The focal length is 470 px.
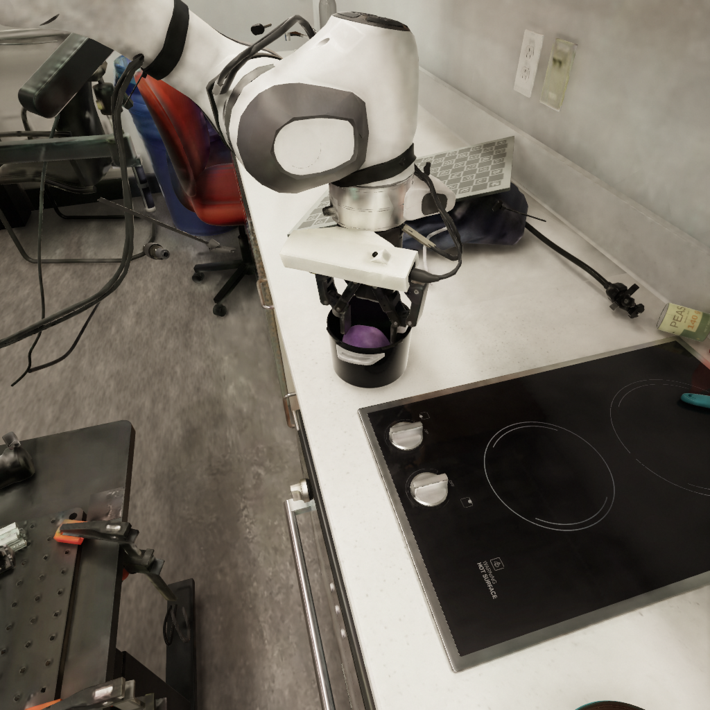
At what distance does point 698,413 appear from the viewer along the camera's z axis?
1.934ft

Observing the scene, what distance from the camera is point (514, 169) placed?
3.585 feet

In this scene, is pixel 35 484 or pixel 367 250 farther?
pixel 35 484

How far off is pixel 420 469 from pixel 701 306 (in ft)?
1.70

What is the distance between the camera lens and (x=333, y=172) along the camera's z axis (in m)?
0.40

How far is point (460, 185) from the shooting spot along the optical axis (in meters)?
0.88

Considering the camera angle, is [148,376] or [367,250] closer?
[367,250]

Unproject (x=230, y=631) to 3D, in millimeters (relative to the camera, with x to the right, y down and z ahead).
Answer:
(-323, 718, 1216)

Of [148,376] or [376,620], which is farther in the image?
[148,376]

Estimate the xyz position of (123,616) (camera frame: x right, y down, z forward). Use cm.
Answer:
(-61.5, 69.7, 124.6)

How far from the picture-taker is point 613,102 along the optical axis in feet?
2.64

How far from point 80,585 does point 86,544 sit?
0.177ft

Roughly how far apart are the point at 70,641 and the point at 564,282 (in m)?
0.87

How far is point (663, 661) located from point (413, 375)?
390 millimetres

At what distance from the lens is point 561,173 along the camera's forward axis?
37.05 inches

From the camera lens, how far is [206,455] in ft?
5.29

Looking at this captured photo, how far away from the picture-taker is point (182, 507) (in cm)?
147.2
